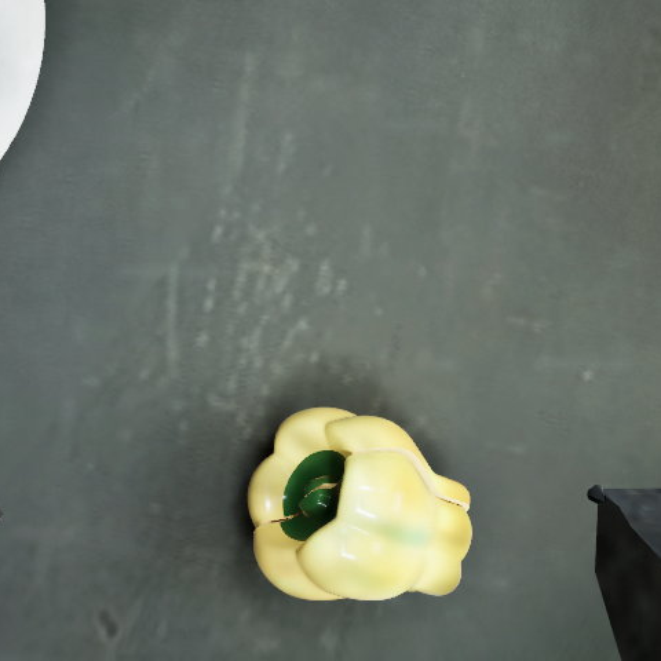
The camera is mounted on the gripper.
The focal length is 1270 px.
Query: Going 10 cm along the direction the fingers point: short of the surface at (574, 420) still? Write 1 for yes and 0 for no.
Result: 1
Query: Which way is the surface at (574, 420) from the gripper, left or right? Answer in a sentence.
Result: Pretty sure it's right.
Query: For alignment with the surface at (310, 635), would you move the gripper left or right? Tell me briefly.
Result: From what I can see, right.
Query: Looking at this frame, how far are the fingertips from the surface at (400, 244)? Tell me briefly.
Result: Roughly 24.4 cm.
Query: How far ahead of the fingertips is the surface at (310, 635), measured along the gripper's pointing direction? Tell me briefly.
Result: Roughly 15.1 cm ahead of the tips.
